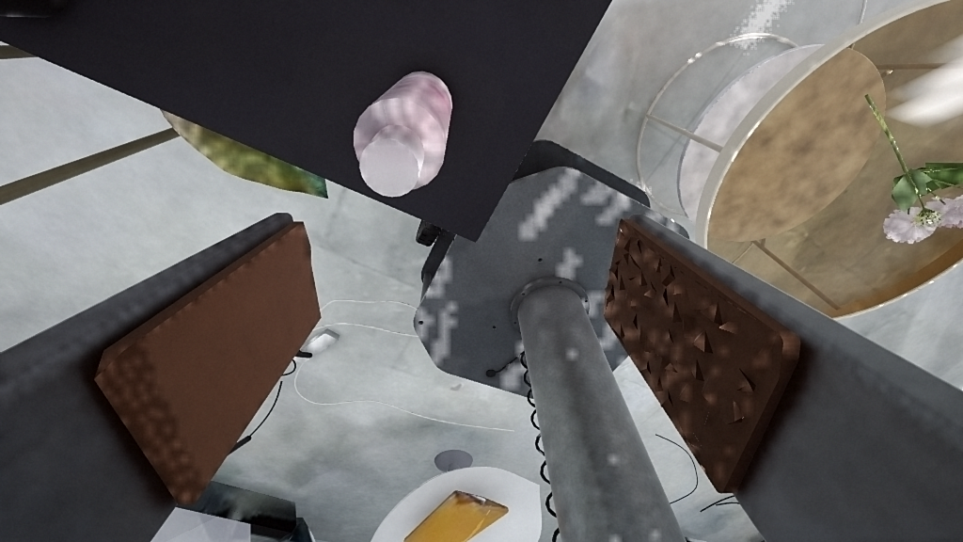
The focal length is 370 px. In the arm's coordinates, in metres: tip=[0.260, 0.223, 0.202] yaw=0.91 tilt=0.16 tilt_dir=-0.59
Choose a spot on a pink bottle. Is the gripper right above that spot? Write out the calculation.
Pink bottle: pixel (418, 108)
Going straight down, the gripper lands at: (462, 109)
Offset right in the picture: about -0.018 m
Offset up in the picture: about 0.019 m
Picture right, in the arm's axes = (cos(yaw), sin(yaw)) = (cos(0.91), sin(0.91)) = (0.614, 0.790)
Picture up, in the arm's axes = (-sin(yaw), cos(yaw)) = (-0.790, 0.614)
Move = offset right * picture right + offset up * picture up = -0.018 * (0.614, 0.790) + 0.019 * (-0.790, 0.614) = (-0.026, -0.003) m
Goal = tip + move = (0.260, 0.223) + (-0.026, -0.003) = (0.234, 0.220) m
Distance to move = sqrt((-0.026)^2 + (-0.003)^2) = 0.026 m
Lined up (within 0.02 m)? 0.026 >= 0.02, so no
